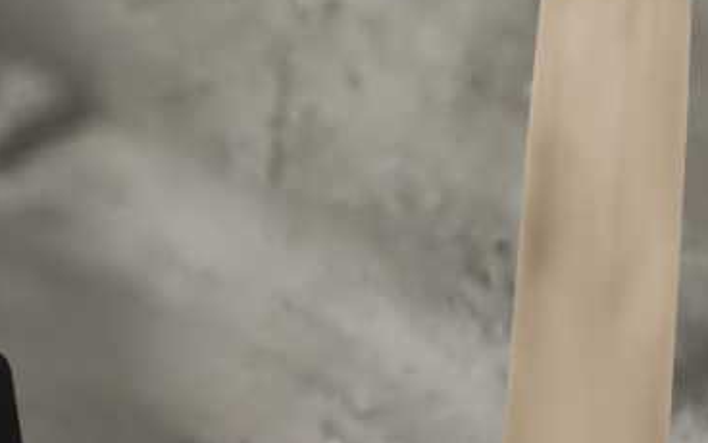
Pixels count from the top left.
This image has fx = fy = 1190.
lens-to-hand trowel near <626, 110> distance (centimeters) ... 19.1
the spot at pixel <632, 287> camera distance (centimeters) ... 19.9
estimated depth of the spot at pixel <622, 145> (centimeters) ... 19.2
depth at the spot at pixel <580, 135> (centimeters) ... 19.4
